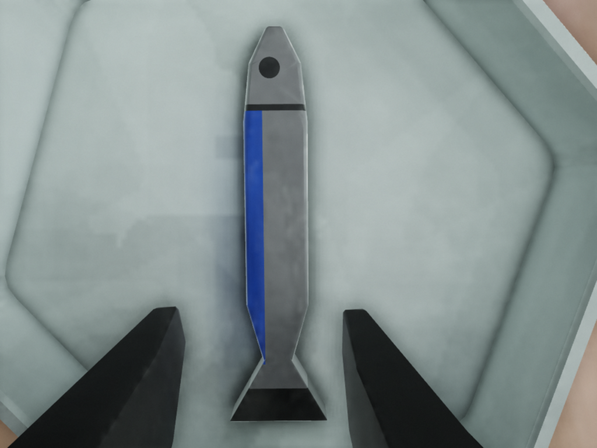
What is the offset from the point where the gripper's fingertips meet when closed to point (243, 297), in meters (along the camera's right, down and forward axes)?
(-0.007, -0.004, 0.009)

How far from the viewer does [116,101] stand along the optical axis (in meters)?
0.093

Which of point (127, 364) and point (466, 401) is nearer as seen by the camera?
point (127, 364)

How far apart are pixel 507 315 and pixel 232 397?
62 mm

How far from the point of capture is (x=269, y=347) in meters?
0.090

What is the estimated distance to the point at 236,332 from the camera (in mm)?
97

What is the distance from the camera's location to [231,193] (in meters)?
0.094

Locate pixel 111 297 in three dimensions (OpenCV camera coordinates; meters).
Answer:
(-0.040, 0.016, 0.096)

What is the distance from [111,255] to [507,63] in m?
0.088

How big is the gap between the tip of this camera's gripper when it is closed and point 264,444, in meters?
0.031

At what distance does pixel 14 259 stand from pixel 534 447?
4.27 inches

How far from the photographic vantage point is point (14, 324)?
9.2 cm

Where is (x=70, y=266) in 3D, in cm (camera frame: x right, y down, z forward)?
(-4.8, 0.9, 9.6)

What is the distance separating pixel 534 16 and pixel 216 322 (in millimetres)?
82

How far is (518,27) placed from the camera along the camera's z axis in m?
0.078

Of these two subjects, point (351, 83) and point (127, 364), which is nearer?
point (127, 364)

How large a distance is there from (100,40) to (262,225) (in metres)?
0.050

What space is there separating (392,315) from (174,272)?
4.8 centimetres

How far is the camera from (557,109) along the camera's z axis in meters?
0.085

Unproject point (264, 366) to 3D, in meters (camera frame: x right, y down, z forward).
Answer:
(-0.007, 0.028, 0.090)

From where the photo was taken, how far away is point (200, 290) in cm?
9.6

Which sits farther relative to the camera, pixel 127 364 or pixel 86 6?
pixel 86 6

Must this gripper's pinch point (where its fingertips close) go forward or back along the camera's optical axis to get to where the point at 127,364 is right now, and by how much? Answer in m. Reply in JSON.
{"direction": "back", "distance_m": 0.021}

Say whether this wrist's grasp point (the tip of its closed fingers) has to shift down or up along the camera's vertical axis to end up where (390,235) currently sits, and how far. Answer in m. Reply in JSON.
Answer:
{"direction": "up", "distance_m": 0.018}

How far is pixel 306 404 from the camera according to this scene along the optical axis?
0.091 metres
